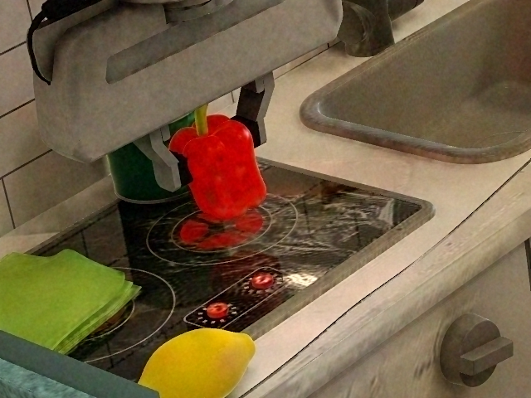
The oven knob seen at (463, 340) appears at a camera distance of 45 inches.
